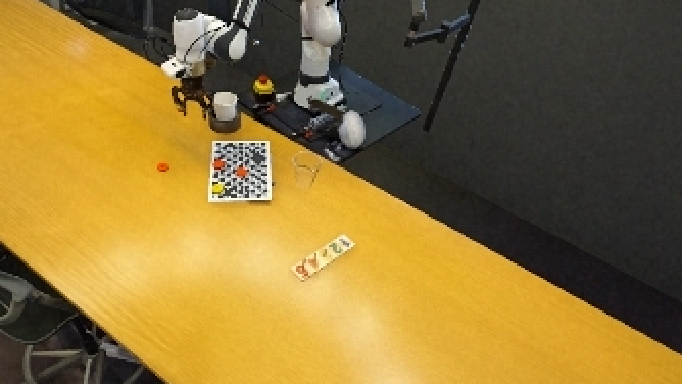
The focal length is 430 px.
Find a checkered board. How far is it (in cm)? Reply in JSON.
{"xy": [235, 152], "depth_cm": 150.9}
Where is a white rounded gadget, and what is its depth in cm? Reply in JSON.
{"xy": [346, 129], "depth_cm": 161.7}
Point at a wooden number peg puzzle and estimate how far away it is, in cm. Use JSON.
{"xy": [305, 268], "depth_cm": 121.9}
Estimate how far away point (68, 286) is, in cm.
108.6
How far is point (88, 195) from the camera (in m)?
1.298
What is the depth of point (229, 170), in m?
1.445
